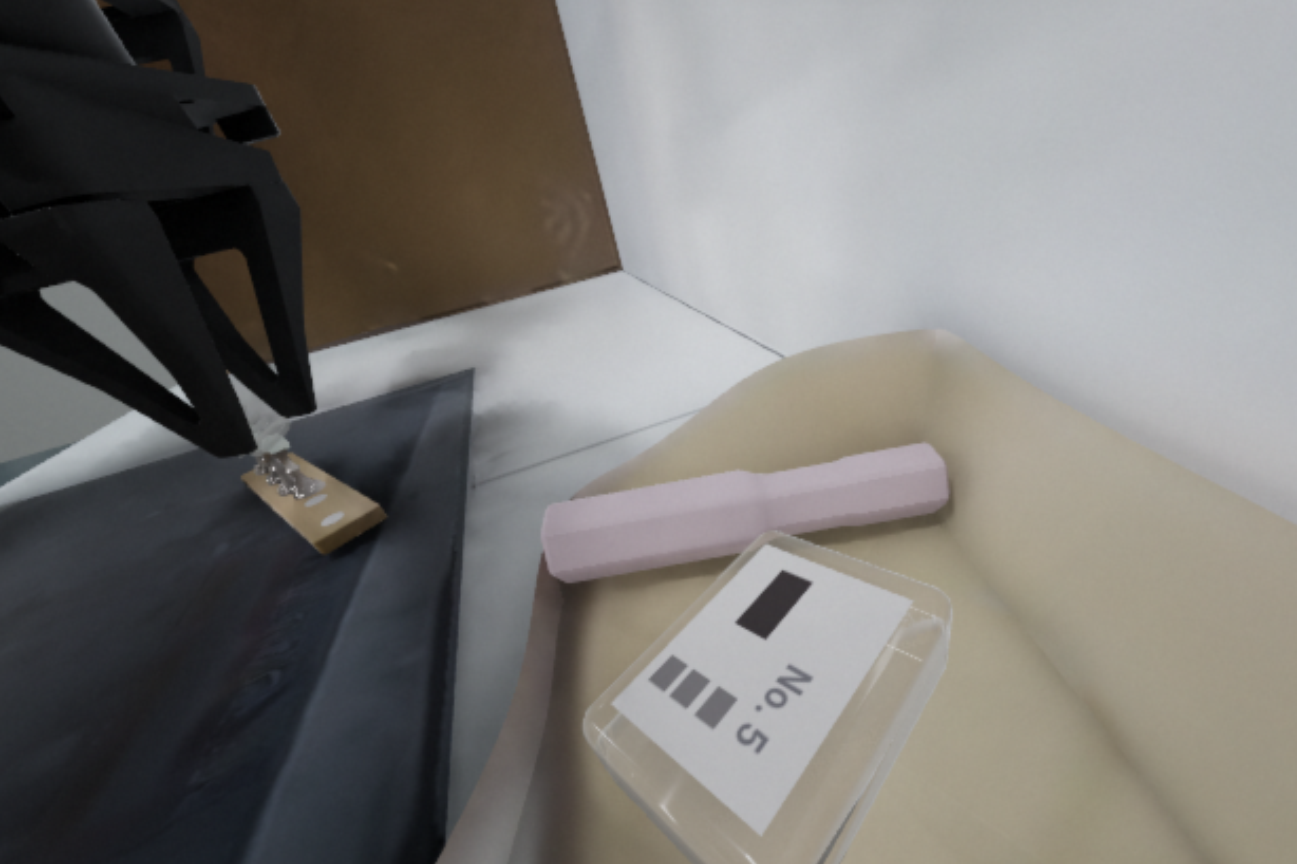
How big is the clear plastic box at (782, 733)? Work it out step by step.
Real size ≈ 5.5 cm
Endpoints: (673, 842), (931, 585)
Size in pixels = √((931 - 673)² + (842 - 585)²) = 364 px
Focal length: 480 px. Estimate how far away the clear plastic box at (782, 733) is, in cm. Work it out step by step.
Distance from the camera = focal length × real size / size in pixels = 480 × 5.5 / 364 = 7.3 cm
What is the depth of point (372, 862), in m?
0.088
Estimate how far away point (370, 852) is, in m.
0.089
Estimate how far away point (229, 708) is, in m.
0.125
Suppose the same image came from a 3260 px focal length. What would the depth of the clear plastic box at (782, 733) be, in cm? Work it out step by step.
Distance from the camera = focal length × real size / size in pixels = 3260 × 5.5 / 364 = 49.3 cm
